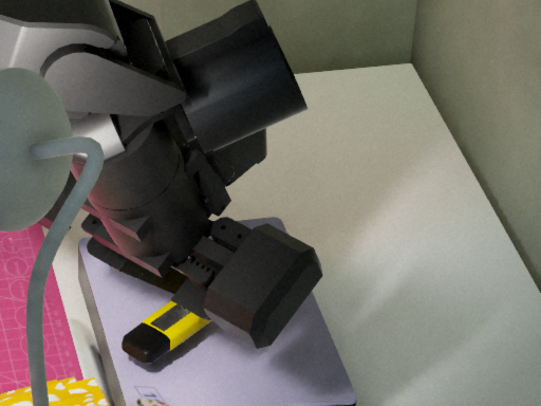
Determine whether the lavender box @ (116, 399) is located at a distance greater than 3 metres from the camera.
Answer:
no
If I drew a straight line from the surface at (371, 338) to the lavender box @ (116, 399), how long would it be? No need to be exact. Reply in plain English.
Answer:
The distance is about 0.2 metres.
i need the depth for the white desk lamp @ (49, 149)
No need to be exact. Reply in plain English.
Answer:
Approximately 0.9 metres.
Who is nearer to the camera, the surface at (209, 130) or the surface at (439, 129)? Reply in plain English.
Answer:
That would be the surface at (209, 130).
How much farther than the surface at (371, 338) is the surface at (335, 19) from the camera? No need to be exact. Reply in plain English.
Answer:
Approximately 0.3 metres.
If I'm looking through this camera, how far away is the surface at (497, 307)? No need to be exact. Reply in plain English.
Answer:
Depth: 1.4 metres.
